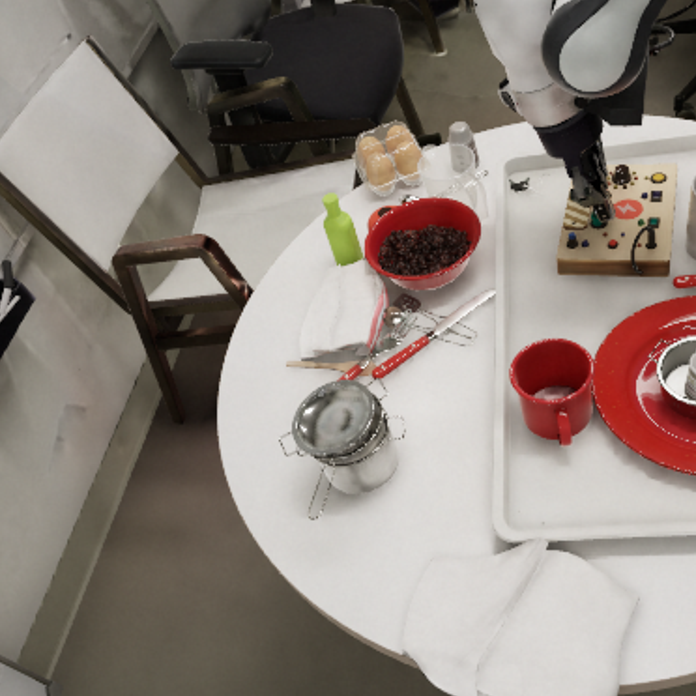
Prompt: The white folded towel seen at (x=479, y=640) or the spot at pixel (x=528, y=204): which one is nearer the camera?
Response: white folded towel seen at (x=479, y=640)

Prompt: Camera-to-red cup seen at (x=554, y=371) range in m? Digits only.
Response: 0.9

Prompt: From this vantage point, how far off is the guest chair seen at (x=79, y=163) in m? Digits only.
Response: 1.8

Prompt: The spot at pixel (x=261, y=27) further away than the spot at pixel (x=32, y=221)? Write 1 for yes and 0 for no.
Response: 1

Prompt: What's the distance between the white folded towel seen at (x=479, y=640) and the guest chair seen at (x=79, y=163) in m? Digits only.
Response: 1.4

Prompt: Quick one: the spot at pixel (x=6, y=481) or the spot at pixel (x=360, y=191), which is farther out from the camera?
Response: spot at pixel (x=6, y=481)

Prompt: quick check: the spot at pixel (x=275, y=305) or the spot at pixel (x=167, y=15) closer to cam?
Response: spot at pixel (x=275, y=305)

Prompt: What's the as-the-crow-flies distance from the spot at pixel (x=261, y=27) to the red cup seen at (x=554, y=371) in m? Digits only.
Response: 1.7

